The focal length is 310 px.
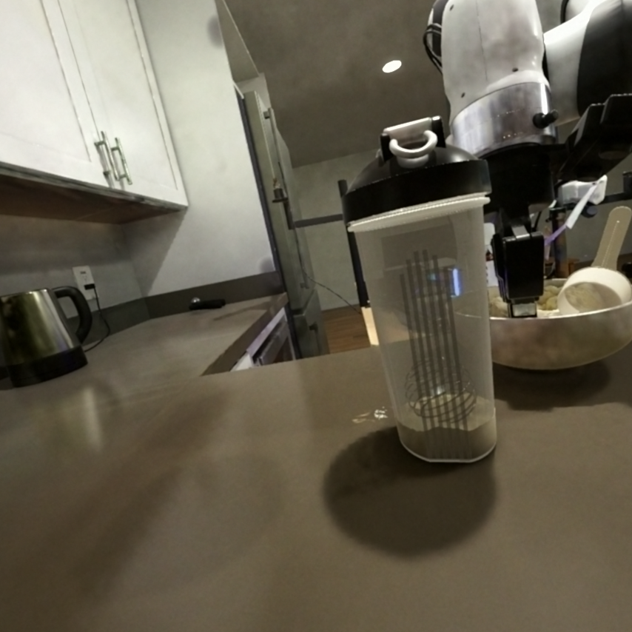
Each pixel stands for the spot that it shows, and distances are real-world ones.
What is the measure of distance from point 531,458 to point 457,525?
0.249ft

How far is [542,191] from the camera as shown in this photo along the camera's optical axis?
0.271 m

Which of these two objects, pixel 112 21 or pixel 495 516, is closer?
pixel 495 516

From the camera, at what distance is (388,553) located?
172mm

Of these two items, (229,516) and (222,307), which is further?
(222,307)

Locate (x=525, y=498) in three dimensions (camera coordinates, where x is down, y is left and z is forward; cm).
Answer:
(10.4, -12.0, 18.5)

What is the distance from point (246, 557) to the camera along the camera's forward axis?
18.7 cm

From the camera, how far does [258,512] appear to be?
0.217 meters

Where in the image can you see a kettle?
[15, 314]

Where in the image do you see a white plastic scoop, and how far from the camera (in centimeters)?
(591, 293), 26.7 centimeters

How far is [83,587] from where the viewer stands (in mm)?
190

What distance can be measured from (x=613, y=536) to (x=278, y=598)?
0.543 feet

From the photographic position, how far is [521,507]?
0.181 metres

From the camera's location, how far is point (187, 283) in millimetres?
1393

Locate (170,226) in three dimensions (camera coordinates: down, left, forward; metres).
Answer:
(-0.392, 0.630, 1.339)

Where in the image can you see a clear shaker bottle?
(429, 269)

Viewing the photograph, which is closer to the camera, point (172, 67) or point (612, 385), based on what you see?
point (612, 385)

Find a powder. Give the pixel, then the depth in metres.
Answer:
[418,439], 0.227 metres

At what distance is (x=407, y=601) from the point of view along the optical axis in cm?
14.9

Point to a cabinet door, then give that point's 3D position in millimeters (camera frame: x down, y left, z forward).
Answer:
(106,71), at (-757, 645, 928)

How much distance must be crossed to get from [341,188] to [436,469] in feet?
3.604

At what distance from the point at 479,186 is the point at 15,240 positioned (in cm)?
121.9

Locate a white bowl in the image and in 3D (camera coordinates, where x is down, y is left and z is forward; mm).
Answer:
[572,333], at (13, -205, 251)
